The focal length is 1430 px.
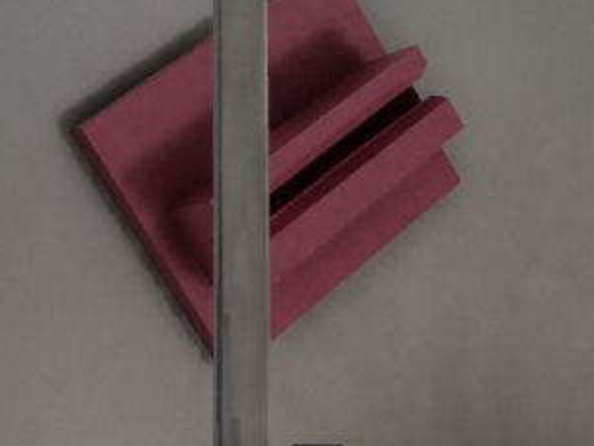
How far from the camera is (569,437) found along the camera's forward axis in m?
0.47

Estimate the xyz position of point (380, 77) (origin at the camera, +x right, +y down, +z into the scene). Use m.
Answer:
(0.023, -0.041, 0.403)

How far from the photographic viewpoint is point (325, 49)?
42.5cm

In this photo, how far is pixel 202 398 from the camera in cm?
40.1

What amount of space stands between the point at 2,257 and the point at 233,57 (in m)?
0.27

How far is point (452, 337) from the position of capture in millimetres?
449

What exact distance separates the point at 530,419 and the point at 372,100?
0.13 m

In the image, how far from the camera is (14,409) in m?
0.37

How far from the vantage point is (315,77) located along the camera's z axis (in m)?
0.42

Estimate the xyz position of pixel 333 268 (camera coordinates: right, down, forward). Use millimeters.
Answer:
(10, 13, 418)

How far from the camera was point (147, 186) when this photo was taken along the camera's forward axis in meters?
0.39

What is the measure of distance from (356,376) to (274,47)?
100 mm

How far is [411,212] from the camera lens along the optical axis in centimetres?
43.5

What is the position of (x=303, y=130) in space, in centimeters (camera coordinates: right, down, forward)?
(0.2, -2.5, 38.8)

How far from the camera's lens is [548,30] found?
1.587 feet
